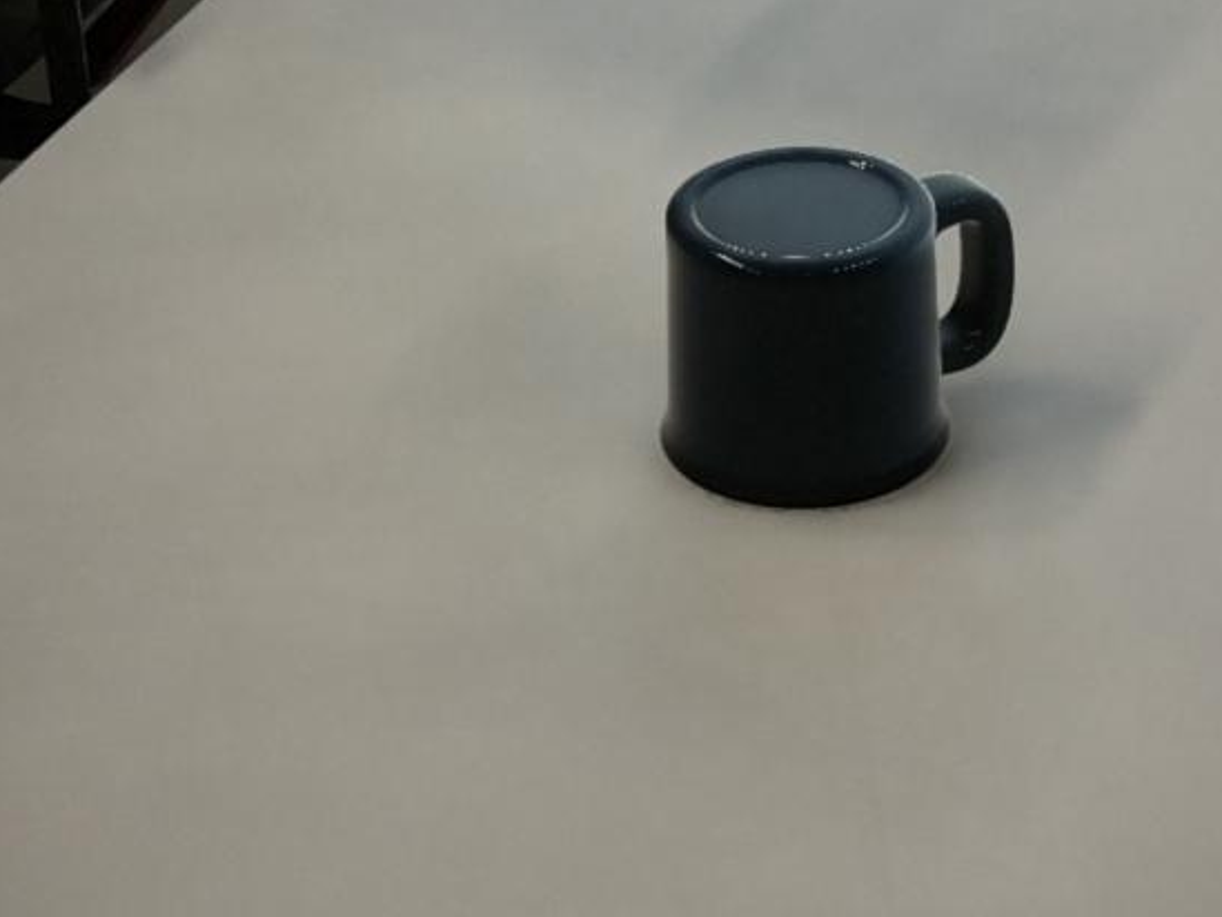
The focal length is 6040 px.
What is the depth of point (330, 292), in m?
2.266
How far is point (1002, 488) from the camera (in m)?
2.124
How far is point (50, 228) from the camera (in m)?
2.319
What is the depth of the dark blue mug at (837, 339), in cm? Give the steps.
Actual size ≈ 13.0 cm
Opposite edges: (832, 507), (843, 149)
Size in the image = sqrt((843 - 832)^2 + (507 - 149)^2) = 358 px
Depth = focal length * actual size / size in the image = 6040 * 13.0 / 358 = 219.3 cm
